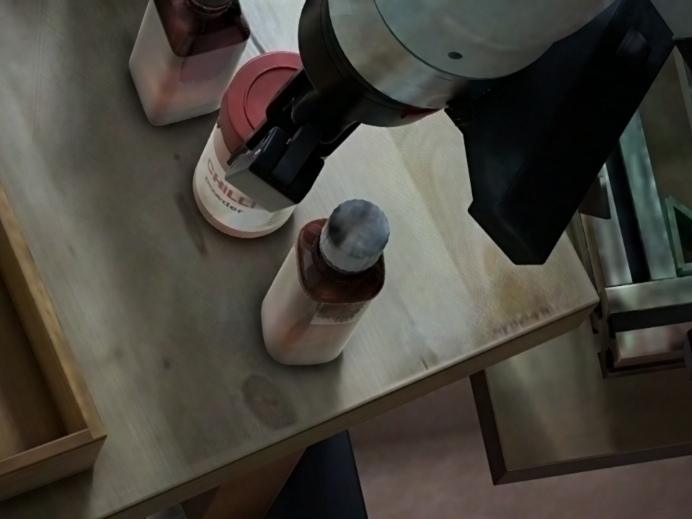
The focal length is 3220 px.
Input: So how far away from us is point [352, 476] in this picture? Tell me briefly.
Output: 2.41 m or so.
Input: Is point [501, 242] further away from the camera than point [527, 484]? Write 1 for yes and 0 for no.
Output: 0
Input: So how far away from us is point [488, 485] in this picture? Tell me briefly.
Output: 2.54 m, roughly.
